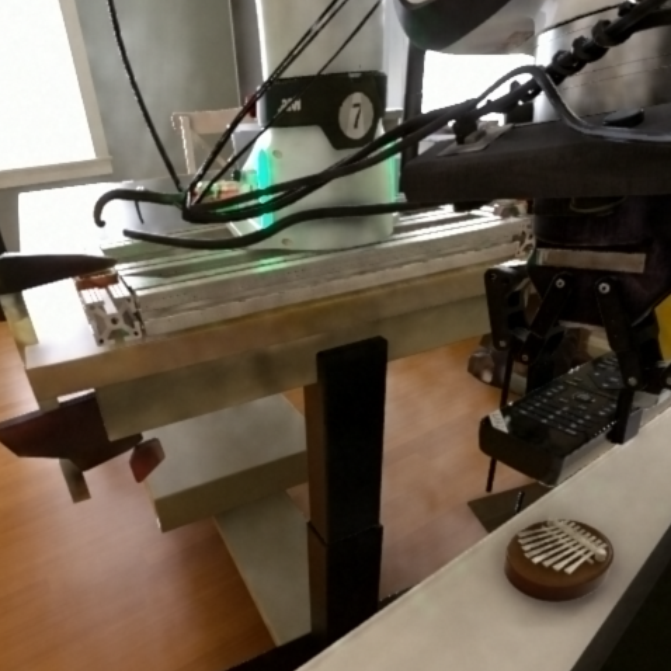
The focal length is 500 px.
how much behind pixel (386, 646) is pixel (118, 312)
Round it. Around 13 cm, I think.
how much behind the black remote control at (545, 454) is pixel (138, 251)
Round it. Around 29 cm, I think.
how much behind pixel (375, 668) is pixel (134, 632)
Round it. Around 66 cm, I think.
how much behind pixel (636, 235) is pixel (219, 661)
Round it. Around 58 cm, I think.
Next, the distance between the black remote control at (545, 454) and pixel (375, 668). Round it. Just about 15 cm.
